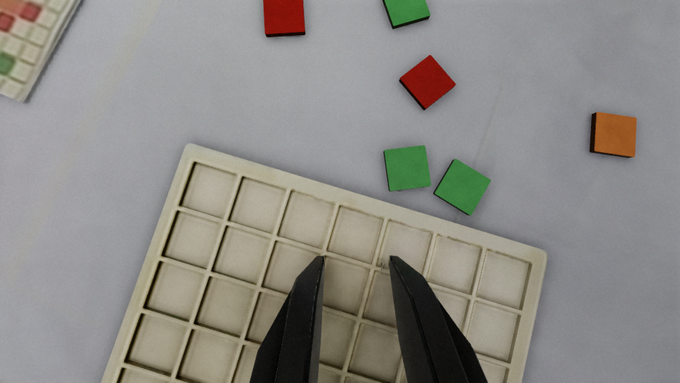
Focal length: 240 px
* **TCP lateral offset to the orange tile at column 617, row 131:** Right 6.3 in
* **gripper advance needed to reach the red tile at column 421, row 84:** 3.3 in
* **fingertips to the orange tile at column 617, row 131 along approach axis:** 2.6 in
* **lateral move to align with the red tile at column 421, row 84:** Right 1.6 in
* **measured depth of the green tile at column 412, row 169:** 5.6 in
